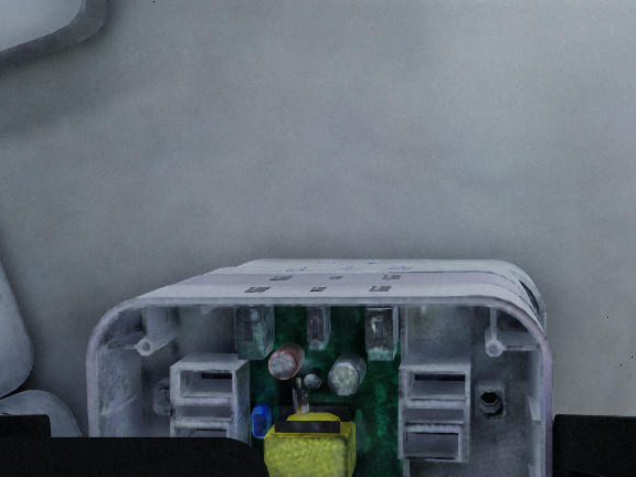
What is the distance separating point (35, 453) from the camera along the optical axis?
120mm

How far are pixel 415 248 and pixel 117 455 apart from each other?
0.183 m

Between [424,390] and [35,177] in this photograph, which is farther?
[35,177]

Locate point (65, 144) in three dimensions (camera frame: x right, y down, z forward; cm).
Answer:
(-7.6, -2.9, 30.8)

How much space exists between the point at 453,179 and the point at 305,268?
0.057 meters

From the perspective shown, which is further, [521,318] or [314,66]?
[314,66]

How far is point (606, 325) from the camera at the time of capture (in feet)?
0.943

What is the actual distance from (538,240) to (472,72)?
51mm

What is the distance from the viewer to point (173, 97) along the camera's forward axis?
0.989 ft

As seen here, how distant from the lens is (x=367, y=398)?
0.217 meters

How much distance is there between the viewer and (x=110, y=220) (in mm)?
308

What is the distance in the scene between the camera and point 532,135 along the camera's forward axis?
287 mm

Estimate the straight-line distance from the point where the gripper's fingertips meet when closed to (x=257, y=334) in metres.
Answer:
0.024

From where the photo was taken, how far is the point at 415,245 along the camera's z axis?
0.965 feet

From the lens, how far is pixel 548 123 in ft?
0.937

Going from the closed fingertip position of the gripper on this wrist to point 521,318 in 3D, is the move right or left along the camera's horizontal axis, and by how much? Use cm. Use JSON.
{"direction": "right", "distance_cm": 4.3}

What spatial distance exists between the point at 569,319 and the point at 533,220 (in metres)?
0.030

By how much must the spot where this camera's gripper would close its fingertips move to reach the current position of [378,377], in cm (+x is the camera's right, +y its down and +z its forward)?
(1.6, -1.2, 1.5)

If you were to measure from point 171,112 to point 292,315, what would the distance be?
107mm

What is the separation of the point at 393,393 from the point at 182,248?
10.9 centimetres

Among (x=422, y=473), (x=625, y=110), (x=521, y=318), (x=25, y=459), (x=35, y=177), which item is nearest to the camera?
(x=25, y=459)

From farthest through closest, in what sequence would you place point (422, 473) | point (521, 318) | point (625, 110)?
1. point (625, 110)
2. point (422, 473)
3. point (521, 318)

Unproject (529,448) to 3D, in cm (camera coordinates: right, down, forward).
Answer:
(4.5, 4.5, 21.6)

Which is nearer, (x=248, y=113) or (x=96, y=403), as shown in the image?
(x=96, y=403)

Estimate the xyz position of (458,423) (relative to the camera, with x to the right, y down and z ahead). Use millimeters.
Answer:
(28, 37, 202)

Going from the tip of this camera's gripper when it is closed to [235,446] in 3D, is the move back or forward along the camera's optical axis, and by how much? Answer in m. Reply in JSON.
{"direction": "back", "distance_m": 0.081}

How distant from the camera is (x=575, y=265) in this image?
28.8 centimetres
